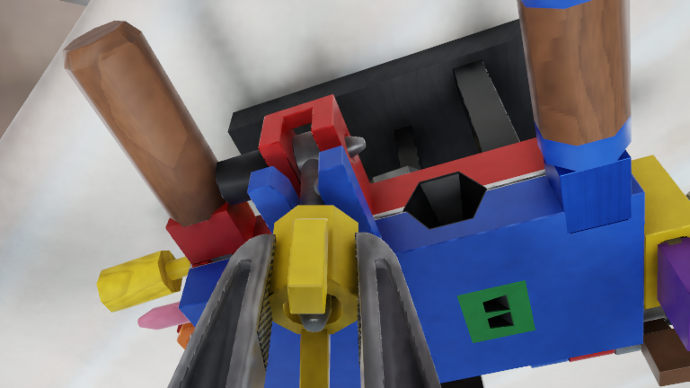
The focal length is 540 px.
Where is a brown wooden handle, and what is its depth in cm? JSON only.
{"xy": [115, 67], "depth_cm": 12.7}
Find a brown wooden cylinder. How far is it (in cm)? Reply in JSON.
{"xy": [591, 91], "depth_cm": 11.0}
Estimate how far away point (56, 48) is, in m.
0.672
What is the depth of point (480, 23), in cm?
22.3
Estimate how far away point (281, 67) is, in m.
0.235
